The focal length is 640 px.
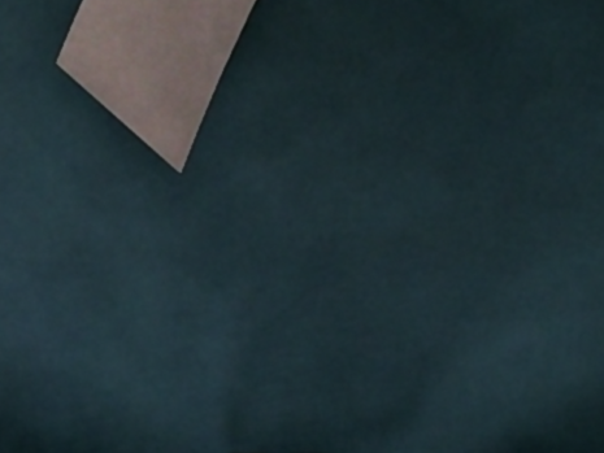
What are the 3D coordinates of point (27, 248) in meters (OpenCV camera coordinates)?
(-0.039, 0.003, 0.087)

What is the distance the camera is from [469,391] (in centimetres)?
10.0

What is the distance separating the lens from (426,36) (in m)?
0.089

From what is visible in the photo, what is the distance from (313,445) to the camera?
0.098 meters

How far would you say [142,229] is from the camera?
3.48 inches

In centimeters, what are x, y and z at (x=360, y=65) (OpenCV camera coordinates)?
(0.7, -2.1, 8.9)

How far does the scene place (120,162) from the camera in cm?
8.6

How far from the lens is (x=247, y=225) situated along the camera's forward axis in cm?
9.0

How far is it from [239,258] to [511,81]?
4.3 centimetres

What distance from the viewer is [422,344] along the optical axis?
97 mm

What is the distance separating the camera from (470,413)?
0.329 ft

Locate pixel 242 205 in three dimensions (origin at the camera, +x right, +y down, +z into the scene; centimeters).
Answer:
(-0.9, -0.3, 9.0)

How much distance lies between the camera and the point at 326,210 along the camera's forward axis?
9.1 cm

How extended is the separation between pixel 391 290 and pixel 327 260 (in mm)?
11
